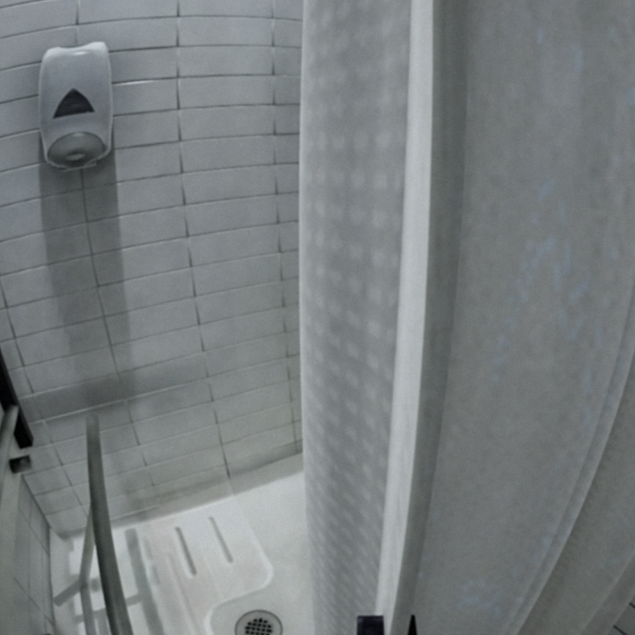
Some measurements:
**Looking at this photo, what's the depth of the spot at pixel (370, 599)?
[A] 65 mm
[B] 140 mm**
B

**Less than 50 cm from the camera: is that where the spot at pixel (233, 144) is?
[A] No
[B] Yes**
A

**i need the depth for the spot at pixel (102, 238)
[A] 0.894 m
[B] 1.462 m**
A

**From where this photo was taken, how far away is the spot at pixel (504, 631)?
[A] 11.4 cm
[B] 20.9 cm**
B

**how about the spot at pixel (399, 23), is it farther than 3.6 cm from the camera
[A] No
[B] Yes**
B

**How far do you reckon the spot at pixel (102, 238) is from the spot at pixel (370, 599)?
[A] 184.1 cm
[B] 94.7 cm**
B

